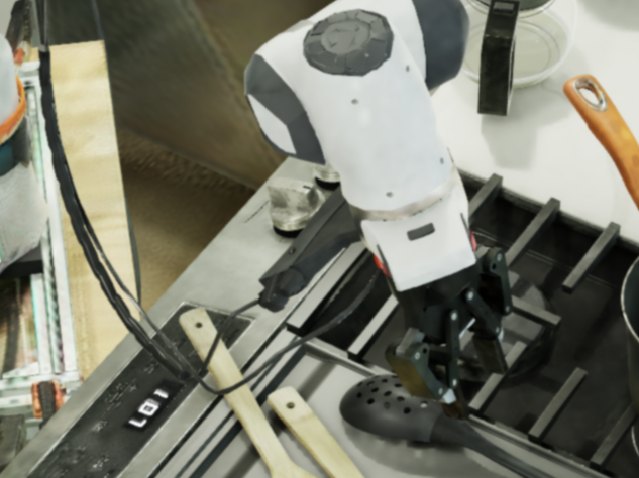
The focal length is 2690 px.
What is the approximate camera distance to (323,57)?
1.969 m

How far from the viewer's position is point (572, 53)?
103.18 inches

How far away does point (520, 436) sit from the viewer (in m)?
2.273

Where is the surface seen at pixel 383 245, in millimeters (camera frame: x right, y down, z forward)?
(48, 5, 2017)

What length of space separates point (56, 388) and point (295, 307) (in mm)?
281

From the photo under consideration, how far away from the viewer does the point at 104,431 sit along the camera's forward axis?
2309 millimetres

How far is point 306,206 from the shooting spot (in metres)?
2.450

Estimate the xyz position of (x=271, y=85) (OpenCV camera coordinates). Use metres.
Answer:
(-0.037, -0.117, 2.045)

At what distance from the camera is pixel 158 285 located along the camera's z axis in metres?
3.669

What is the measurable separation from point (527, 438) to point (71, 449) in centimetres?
39.0

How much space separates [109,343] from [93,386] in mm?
272

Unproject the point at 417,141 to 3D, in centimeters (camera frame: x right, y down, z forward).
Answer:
(7.2, -7.2, 199.5)

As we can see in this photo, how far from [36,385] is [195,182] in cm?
129.9

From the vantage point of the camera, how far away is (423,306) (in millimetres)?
2084

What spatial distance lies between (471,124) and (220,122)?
105.2 cm

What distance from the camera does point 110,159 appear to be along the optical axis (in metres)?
2.818

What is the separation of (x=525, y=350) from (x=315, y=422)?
198 mm

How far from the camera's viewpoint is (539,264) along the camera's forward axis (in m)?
2.457
